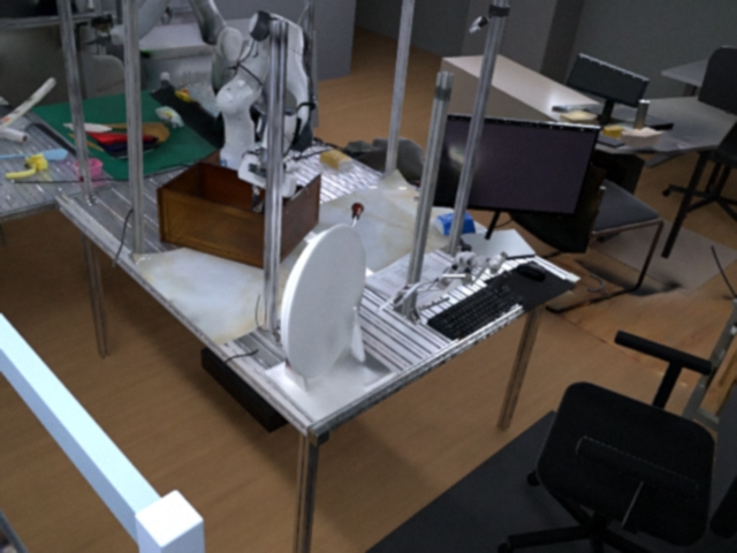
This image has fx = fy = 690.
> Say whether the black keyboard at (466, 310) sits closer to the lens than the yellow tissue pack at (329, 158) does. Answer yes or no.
Yes.
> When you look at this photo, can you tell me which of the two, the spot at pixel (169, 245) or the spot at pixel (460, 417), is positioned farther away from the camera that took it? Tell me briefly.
The spot at pixel (460, 417) is farther.
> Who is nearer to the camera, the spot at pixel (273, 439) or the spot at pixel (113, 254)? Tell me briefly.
The spot at pixel (113, 254), I think.
